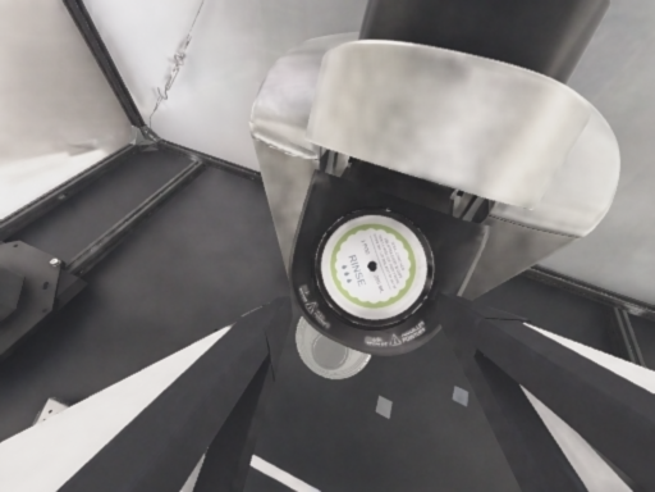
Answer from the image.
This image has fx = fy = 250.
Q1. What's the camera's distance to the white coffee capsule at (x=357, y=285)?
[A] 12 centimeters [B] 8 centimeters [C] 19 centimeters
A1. A

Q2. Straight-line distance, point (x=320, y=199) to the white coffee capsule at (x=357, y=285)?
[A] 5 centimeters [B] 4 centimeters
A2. A

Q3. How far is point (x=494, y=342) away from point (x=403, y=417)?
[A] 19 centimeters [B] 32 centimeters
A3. B

